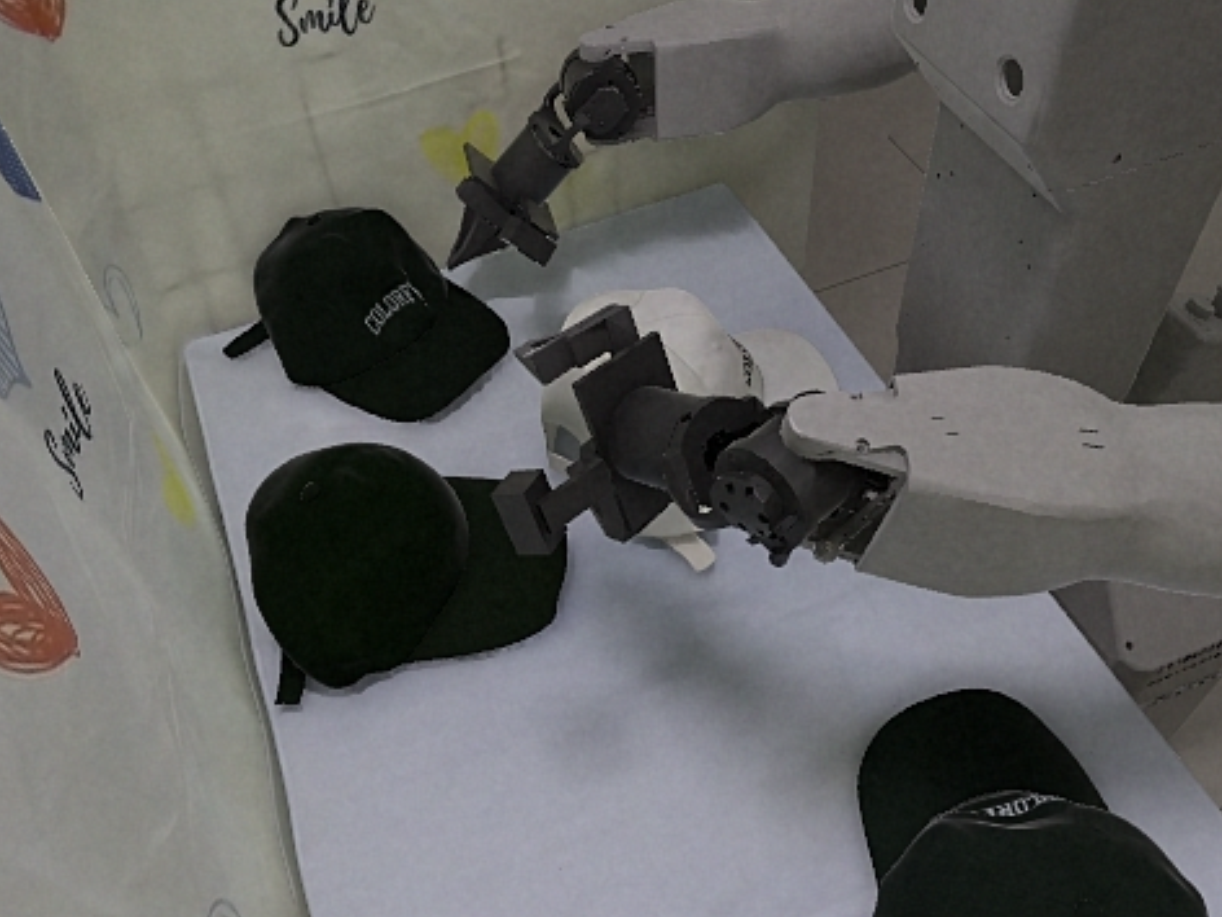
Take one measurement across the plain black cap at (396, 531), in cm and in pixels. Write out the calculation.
Actual span: about 17.4 cm
Edge pixels: (372, 443), (431, 660)
Span in the image = sqrt((431 - 372)^2 + (660 - 443)^2) = 225 px
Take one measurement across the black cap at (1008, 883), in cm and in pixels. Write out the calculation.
Actual span: about 17.8 cm
Edge pixels: (878, 885), (1190, 881)
Span in the image = sqrt((1190 - 878)^2 + (885 - 881)^2) = 312 px
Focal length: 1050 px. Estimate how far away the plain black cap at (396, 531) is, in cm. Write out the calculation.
Distance = focal length * actual span / span in the image = 1050 * 17.4 / 225 = 81.2 cm
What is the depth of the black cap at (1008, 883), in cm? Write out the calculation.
Distance = focal length * actual span / span in the image = 1050 * 17.8 / 312 = 59.9 cm
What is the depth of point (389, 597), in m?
0.78
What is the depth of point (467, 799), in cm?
76.0
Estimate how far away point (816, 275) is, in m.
2.17
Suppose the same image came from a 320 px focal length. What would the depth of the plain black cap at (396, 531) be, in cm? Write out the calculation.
Distance = focal length * actual span / span in the image = 320 * 17.4 / 225 = 24.7 cm
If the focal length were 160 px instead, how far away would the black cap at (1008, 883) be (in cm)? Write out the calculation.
Distance = focal length * actual span / span in the image = 160 * 17.8 / 312 = 9.1 cm
